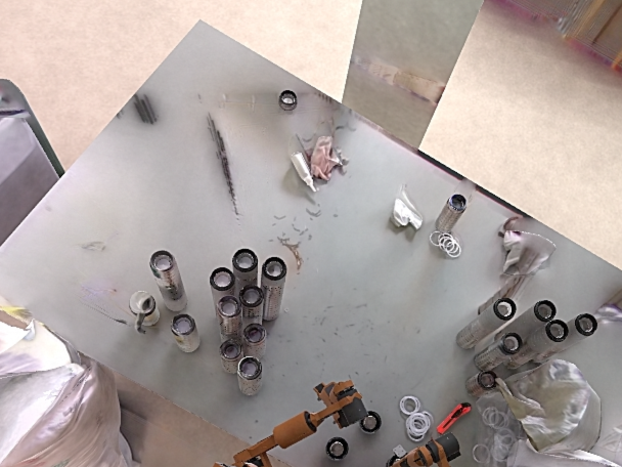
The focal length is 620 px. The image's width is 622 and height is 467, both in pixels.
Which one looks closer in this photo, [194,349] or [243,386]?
[243,386]

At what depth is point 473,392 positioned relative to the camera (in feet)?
6.37

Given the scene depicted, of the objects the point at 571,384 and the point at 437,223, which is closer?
the point at 571,384

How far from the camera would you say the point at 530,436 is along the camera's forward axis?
1724 mm

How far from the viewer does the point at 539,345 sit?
177.3 cm

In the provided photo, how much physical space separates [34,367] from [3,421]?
0.17 metres

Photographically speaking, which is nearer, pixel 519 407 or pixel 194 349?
pixel 519 407

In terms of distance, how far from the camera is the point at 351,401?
4.792 ft

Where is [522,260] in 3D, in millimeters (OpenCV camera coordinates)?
(760, 97, 2175)

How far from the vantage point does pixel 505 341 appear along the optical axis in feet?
6.00

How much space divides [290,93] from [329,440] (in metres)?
1.26

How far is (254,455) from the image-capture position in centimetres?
152.4

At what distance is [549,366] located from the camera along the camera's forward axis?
6.164ft

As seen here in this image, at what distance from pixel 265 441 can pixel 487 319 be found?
73.2 centimetres

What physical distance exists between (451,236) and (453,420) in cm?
65.8

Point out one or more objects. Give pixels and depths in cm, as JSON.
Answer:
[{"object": "large white sack", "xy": [33, 451], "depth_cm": 179.4}]

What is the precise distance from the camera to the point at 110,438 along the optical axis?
2.29 meters

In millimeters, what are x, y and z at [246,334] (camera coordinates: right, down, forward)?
(-185, 294, 1824)
